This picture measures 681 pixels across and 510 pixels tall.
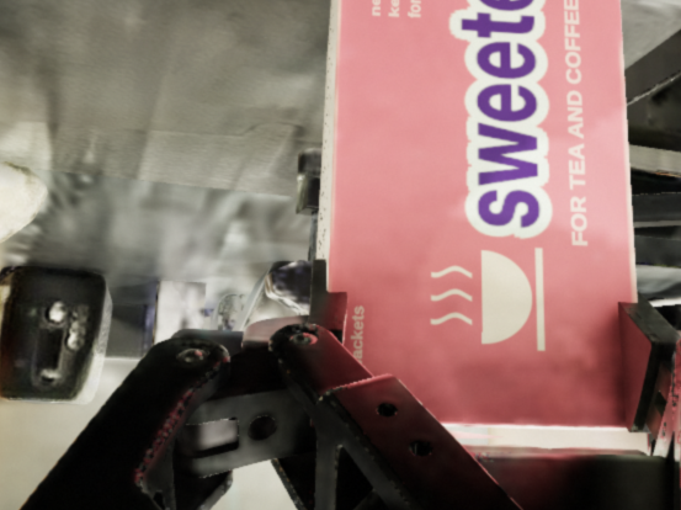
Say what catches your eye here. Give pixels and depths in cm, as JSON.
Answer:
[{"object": "black toaster", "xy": [70, 303], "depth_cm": 98.2}]

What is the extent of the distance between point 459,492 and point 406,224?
77 millimetres

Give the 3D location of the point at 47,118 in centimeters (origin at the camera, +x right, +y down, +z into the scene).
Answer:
(-20.3, -9.4, 49.4)

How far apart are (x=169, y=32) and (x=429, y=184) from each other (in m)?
0.272

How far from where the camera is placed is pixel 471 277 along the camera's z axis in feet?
0.491

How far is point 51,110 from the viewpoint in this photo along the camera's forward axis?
0.480m

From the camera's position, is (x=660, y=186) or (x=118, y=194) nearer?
(x=118, y=194)

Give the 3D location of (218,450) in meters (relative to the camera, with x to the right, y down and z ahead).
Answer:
(-0.021, 0.033, 0.120)

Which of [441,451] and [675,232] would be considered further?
[675,232]

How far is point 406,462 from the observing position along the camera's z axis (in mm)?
87

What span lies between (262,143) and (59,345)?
587mm

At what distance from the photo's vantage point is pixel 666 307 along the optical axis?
110.1 cm

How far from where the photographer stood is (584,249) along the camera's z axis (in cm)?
15.2

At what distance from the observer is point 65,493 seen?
0.086 metres

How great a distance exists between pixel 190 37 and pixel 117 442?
1.070ft

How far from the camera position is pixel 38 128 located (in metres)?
0.512

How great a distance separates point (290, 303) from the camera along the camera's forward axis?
427 millimetres
